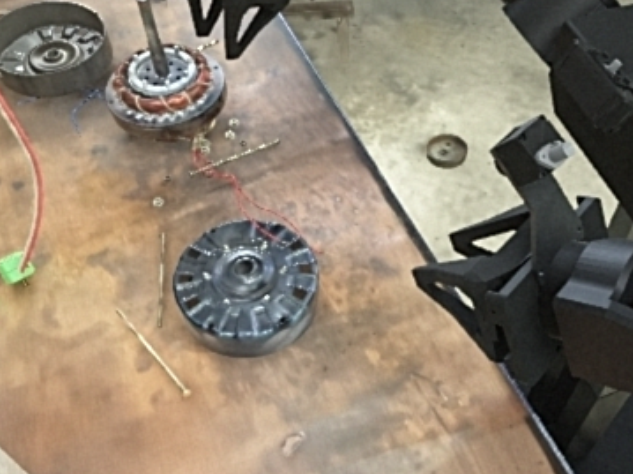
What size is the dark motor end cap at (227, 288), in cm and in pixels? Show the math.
Real size ≈ 13.9 cm
Edges: (172, 288), (319, 288)
Size in pixels = 319 − 172 = 147 px
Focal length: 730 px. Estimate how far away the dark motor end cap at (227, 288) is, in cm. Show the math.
Depth = focal length × real size ÷ size in pixels = 730 × 13.9 ÷ 147 = 69.0 cm
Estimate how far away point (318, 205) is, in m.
0.826
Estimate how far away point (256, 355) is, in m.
0.703
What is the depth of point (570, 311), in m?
0.361
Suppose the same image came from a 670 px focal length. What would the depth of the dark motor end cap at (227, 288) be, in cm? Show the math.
Depth = focal length × real size ÷ size in pixels = 670 × 13.9 ÷ 147 = 63.4 cm
